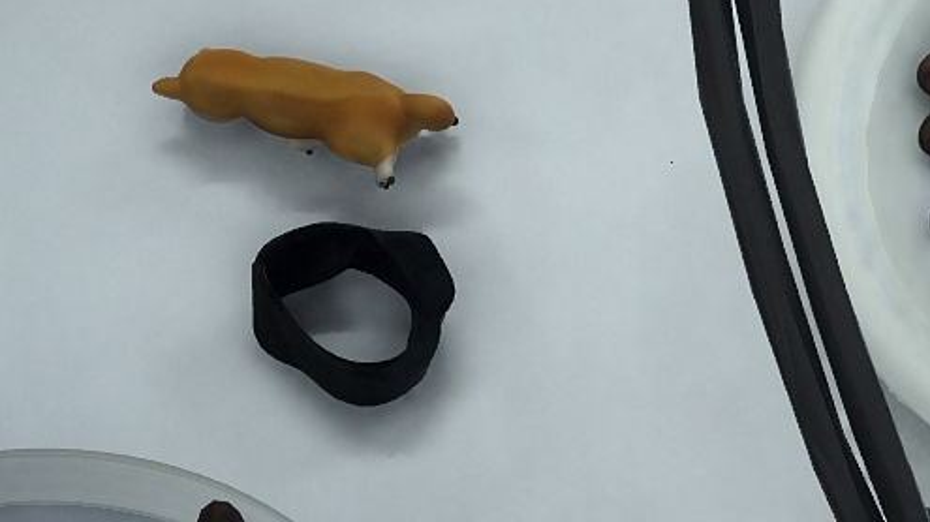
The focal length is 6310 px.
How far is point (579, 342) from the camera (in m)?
1.035
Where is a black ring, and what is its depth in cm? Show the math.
Position in the image: (339, 246)
Edge pixels: (252, 302), (441, 325)
Apparent size = √((441 − 252)² + (325 − 302)²) = 190 px
Physical size ≈ 3.2 cm
Depth = focal length × physical size ÷ apparent size = 6310 × 3.2 ÷ 190 = 106.3 cm
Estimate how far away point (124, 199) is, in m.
1.046
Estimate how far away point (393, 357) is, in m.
1.014
